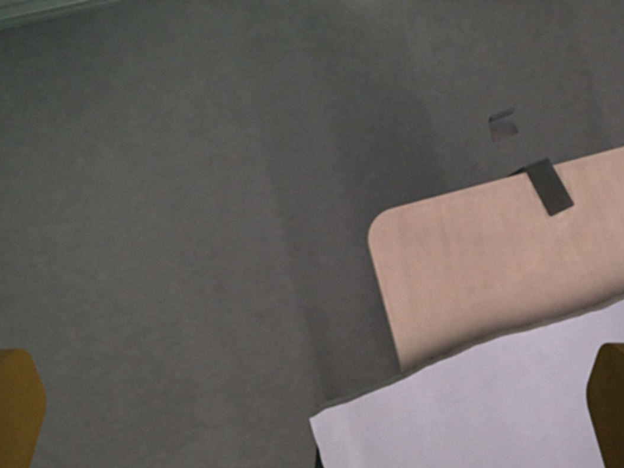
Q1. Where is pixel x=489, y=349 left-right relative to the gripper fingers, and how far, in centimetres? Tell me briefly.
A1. For pixel x=489, y=349: 12 cm to the right.

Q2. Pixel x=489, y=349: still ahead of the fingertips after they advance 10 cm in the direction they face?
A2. yes

